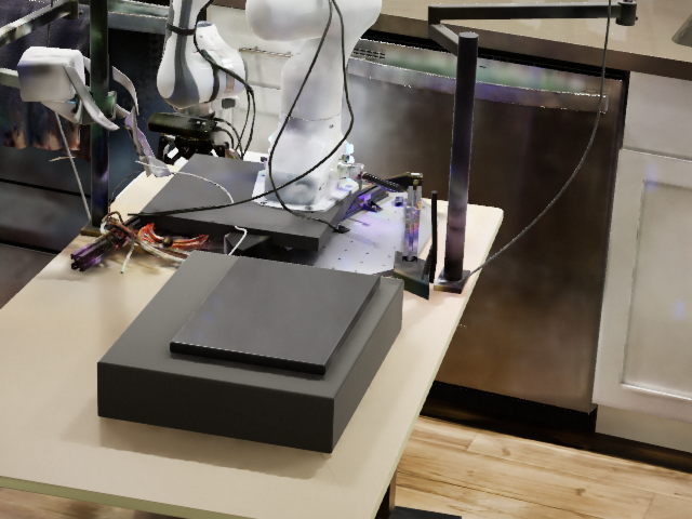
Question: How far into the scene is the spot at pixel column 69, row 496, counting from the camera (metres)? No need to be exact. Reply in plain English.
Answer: Depth: 2.9 meters.

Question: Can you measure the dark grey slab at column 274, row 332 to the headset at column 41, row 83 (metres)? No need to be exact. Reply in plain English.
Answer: That's roughly 0.7 meters.

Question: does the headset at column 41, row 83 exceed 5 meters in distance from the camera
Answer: No

